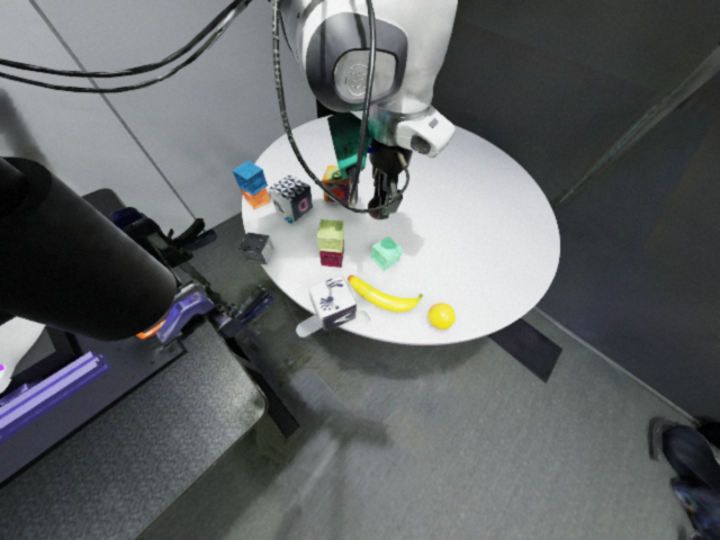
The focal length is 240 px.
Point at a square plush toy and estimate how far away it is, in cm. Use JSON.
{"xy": [293, 197], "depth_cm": 61.3}
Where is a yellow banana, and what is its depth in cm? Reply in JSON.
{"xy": [377, 297], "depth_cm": 54.0}
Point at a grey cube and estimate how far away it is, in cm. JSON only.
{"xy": [257, 249], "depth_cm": 56.2}
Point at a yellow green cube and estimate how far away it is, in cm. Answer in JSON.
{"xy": [330, 236], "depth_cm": 52.8}
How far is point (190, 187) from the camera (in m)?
1.287
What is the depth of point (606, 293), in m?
1.082
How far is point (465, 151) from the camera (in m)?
0.923
